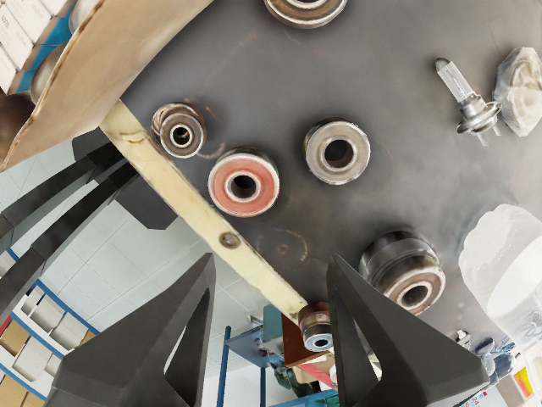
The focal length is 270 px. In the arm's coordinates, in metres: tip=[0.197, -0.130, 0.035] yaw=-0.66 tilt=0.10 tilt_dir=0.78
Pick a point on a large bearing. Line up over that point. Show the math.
Large bearing: at (372, 269)
Spot straight below the gripper: (270, 209)
Offset right in the image ≈ 0.063 m
Offset up in the image ≈ -0.029 m
Image right, in the arm's axes = (cos(yaw), sin(yaw)) = (cos(-0.66), sin(-0.66)) = (0.790, -0.613)
Image up, in the arm's axes = (-sin(yaw), cos(yaw)) = (0.613, 0.790)
Move = offset right * image right + offset up * image up = 0.063 * (0.790, -0.613) + (-0.029) * (0.613, 0.790) = (0.032, -0.062) m
Target = tip + move = (0.197, -0.130) + (0.032, -0.062) = (0.229, -0.192) m
Distance to move = sqrt(0.032^2 + (-0.062)^2) = 0.070 m
Already lined up (within 0.02 m)? 0.070 >= 0.02, so no
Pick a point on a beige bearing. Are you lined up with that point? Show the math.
Beige bearing: at (323, 130)
Spot straight below the gripper: (270, 209)
Offset right in the image ≈ 0.025 m
Offset up in the image ≈ 0.051 m
Image right, in the arm's axes = (cos(yaw), sin(yaw)) = (cos(-0.66), sin(-0.66)) = (0.790, -0.613)
Image up, in the arm's axes = (-sin(yaw), cos(yaw)) = (0.613, 0.790)
Move = offset right * image right + offset up * image up = 0.025 * (0.790, -0.613) + 0.051 * (0.613, 0.790) = (0.051, 0.025) m
Target = tip + move = (0.197, -0.130) + (0.051, 0.025) = (0.248, -0.105) m
Distance to move = sqrt(0.051^2 + 0.025^2) = 0.057 m
Lined up (within 0.02 m)? 0.057 >= 0.02, so no
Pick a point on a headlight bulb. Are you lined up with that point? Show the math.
Headlight bulb: at (478, 116)
Spot straight below the gripper: (270, 209)
Offset right in the image ≈ 0.111 m
Offset up in the image ≈ 0.070 m
Image right, in the arm's axes = (cos(yaw), sin(yaw)) = (cos(-0.66), sin(-0.66)) = (0.790, -0.613)
Image up, in the arm's axes = (-sin(yaw), cos(yaw)) = (0.613, 0.790)
Move = offset right * image right + offset up * image up = 0.111 * (0.790, -0.613) + 0.070 * (0.613, 0.790) = (0.131, -0.013) m
Target = tip + move = (0.197, -0.130) + (0.131, -0.013) = (0.328, -0.143) m
Distance to move = sqrt(0.131^2 + (-0.013)^2) = 0.132 m
Lined up (within 0.02 m)? 0.132 >= 0.02, so no
